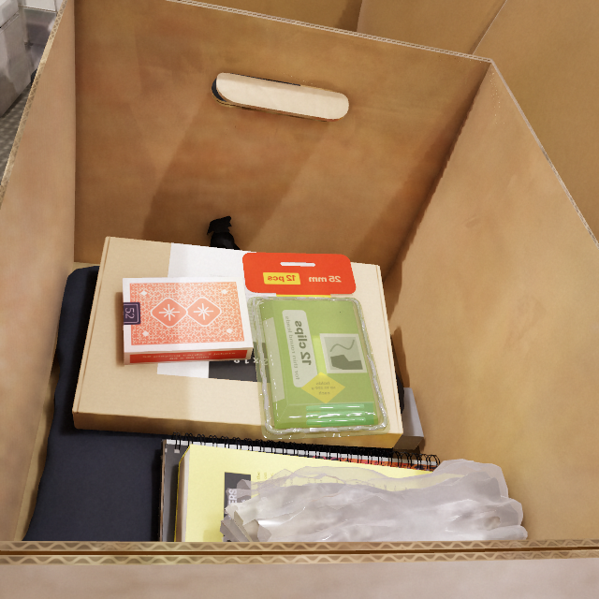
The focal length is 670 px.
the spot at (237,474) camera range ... 0.42 metres
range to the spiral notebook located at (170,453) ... 0.44 metres
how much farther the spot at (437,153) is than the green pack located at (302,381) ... 0.09 metres
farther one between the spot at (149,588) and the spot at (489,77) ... The spot at (489,77)
